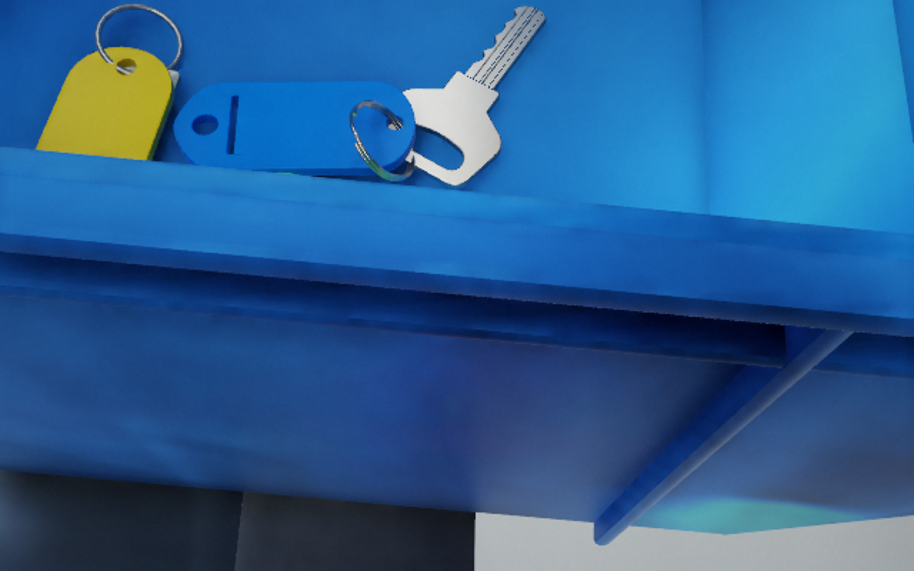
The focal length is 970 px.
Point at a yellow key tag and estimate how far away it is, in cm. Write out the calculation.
Pixel: (99, 89)
Edge pixels: (71, 69), (171, 106)
Size in the image = √((171 - 71)² + (106 - 69)²) = 107 px
Actual size ≈ 2.2 cm
Depth = focal length × actual size / size in the image = 970 × 2.2 / 107 = 19.9 cm
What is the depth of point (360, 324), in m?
0.09
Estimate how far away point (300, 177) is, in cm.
7.6
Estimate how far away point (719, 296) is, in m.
0.07
